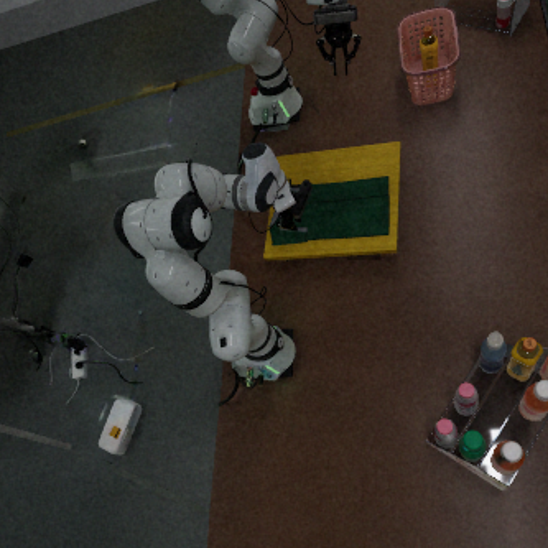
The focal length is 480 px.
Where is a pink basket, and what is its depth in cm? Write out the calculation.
Pixel: (448, 15)
Endpoints: (399, 61), (460, 51)
Size in the image = sqrt((460 - 399)^2 + (61 - 51)^2) = 62 px
True size ≈ 20.5 cm
Distance from the camera = focal length * true size / size in the image = 480 * 20.5 / 62 = 158.7 cm
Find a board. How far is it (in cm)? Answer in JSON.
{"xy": [320, 165], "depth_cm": 173.5}
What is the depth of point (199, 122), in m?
3.110
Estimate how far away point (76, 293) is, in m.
2.903
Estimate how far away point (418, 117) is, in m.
1.780
